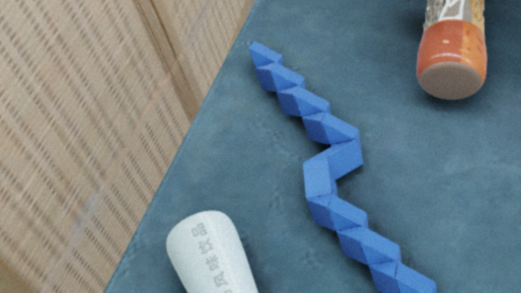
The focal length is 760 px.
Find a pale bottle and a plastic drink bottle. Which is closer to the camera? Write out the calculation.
Pale bottle: pixel (215, 255), depth ≈ 58.6 cm
Plastic drink bottle: pixel (453, 22), depth ≈ 67.4 cm
Comparison: 58.6 < 67.4
Answer: pale bottle
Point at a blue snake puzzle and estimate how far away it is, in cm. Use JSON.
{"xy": [335, 209], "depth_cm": 61.7}
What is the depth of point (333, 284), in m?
0.61
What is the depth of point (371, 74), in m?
0.73
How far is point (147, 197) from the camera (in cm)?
144.8
